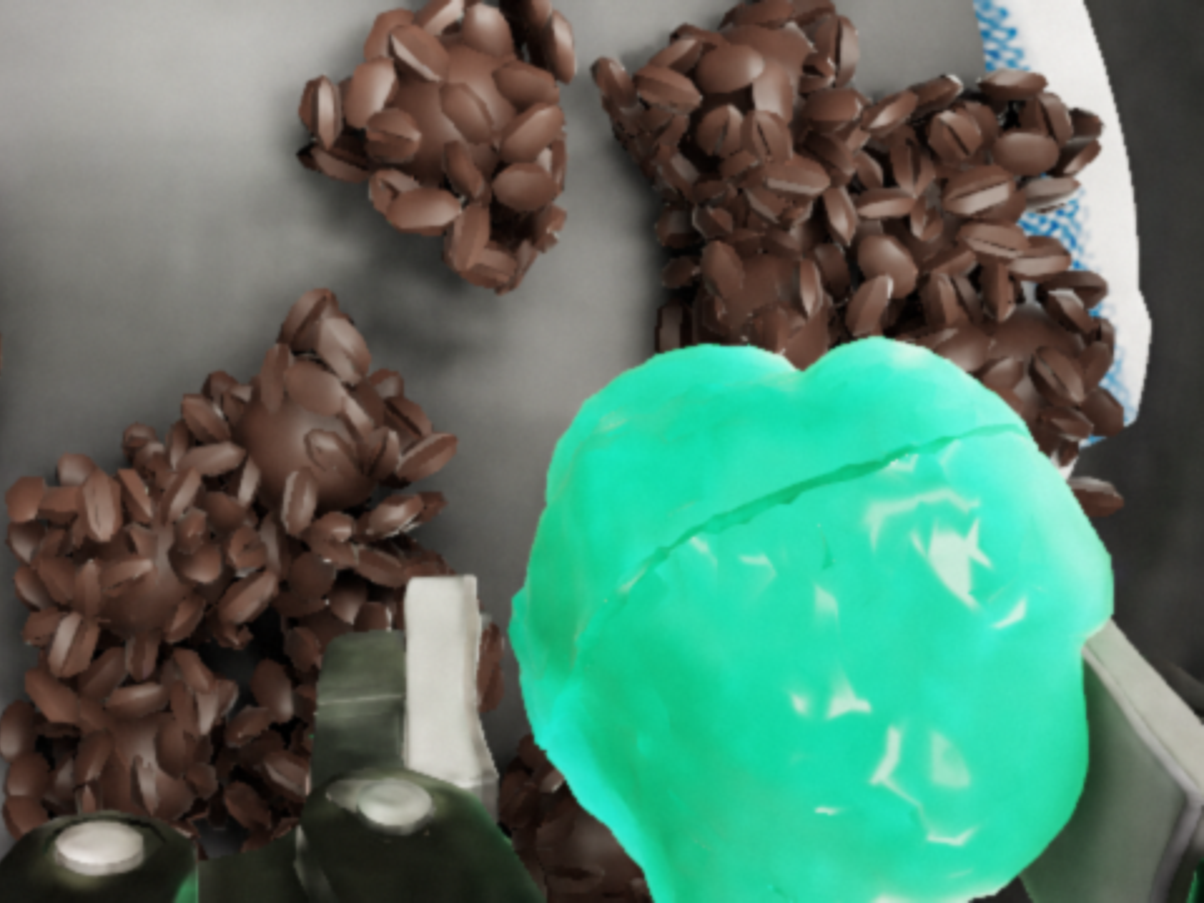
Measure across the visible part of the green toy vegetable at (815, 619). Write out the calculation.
Physical size ≈ 4.9 cm
Edge pixels: (512, 619), (1108, 619)
Size in the image = 1108 - 512 = 596 px
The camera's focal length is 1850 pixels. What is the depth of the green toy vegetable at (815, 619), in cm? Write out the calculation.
Distance = focal length · physical size / size in the image = 1850 · 4.9 / 596 = 15.2 cm
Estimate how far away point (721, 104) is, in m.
0.242
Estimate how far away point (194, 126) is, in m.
0.260
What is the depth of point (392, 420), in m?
0.252
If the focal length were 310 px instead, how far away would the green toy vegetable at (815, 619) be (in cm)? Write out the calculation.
Distance = focal length · physical size / size in the image = 310 · 4.9 / 596 = 2.5 cm
